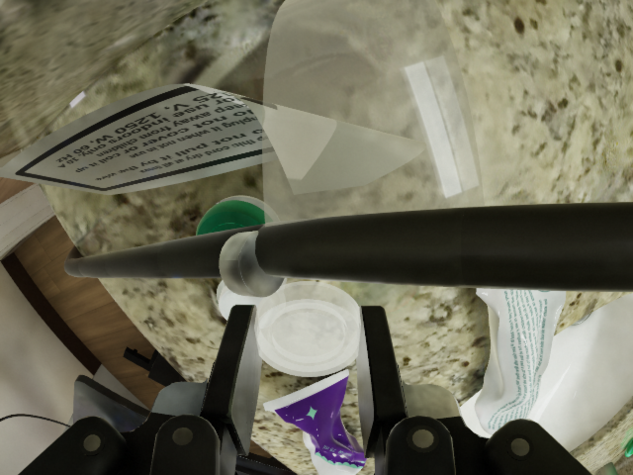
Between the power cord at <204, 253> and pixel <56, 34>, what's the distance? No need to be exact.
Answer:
7 cm
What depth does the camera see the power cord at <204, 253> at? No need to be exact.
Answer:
5 cm
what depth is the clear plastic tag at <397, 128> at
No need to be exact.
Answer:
3 cm
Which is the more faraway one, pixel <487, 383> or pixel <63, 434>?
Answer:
pixel <487, 383>
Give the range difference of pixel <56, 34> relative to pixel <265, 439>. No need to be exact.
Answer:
-17 cm
